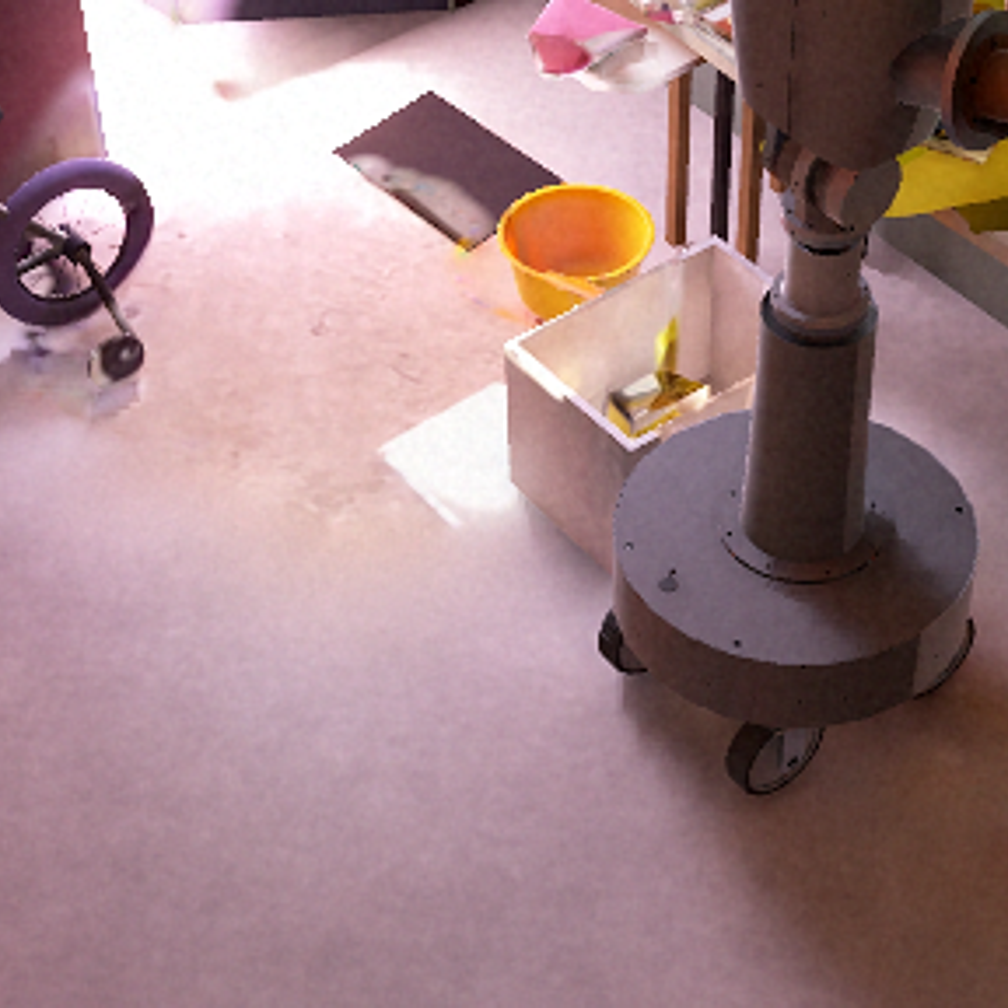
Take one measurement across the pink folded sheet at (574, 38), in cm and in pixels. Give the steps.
Actual size ≈ 19.2 cm
Endpoints: (528, 38), (644, 38)
Size in the image = 644 - 528 = 116 px
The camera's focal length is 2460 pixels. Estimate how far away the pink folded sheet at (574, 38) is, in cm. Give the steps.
Distance from the camera = focal length * actual size / size in the image = 2460 * 19.2 / 116 = 407.2 cm
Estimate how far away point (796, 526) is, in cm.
356.6
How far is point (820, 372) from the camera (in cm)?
336.0
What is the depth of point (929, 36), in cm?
292.5
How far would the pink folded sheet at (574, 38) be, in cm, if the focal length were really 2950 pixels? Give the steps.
Distance from the camera = focal length * actual size / size in the image = 2950 * 19.2 / 116 = 488.3 cm
